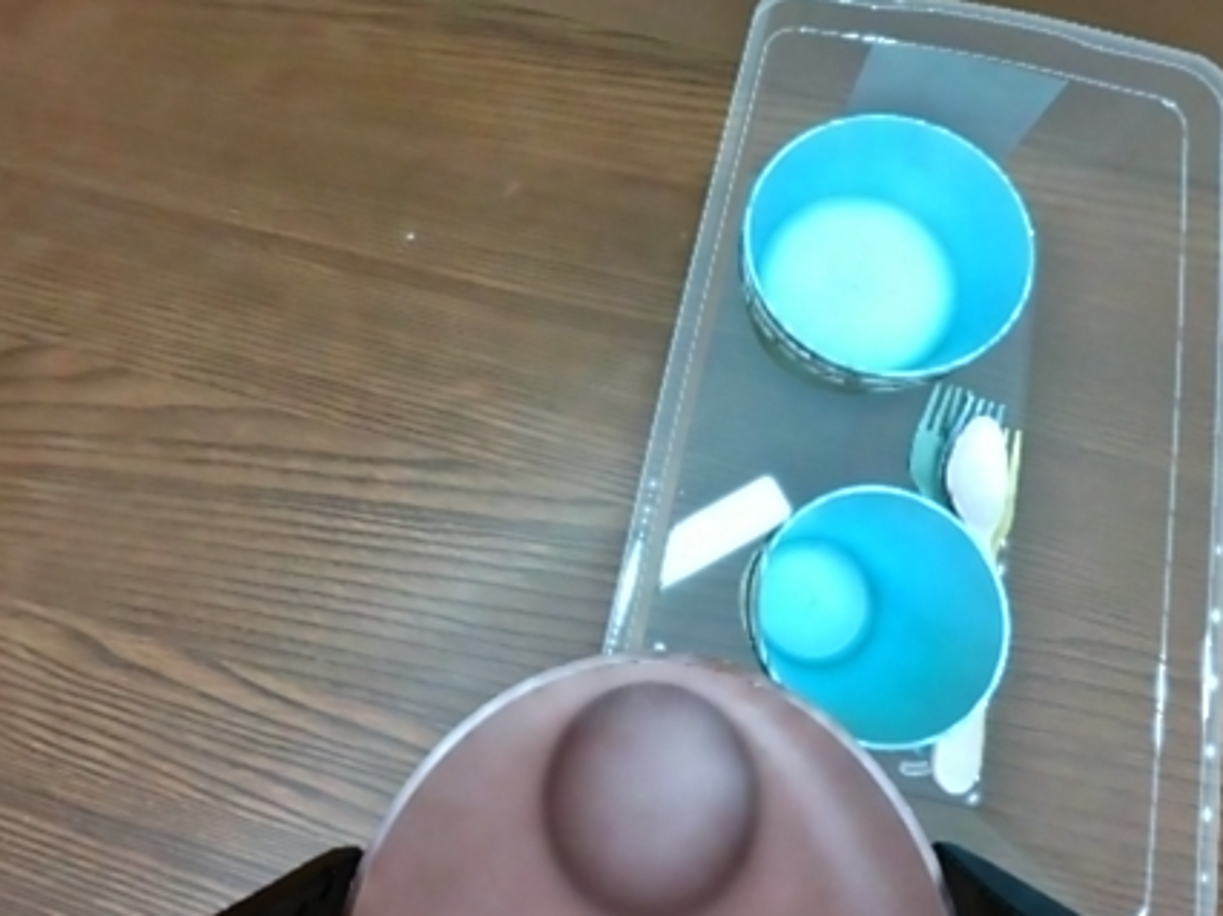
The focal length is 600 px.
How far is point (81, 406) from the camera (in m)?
0.300
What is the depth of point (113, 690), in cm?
27.2
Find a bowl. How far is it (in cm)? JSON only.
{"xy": [940, 256], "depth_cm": 28.9}
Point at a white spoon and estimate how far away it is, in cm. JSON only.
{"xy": [977, 498], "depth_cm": 27.1}
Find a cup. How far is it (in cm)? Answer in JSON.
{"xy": [868, 581], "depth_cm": 25.7}
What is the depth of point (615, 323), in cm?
31.0
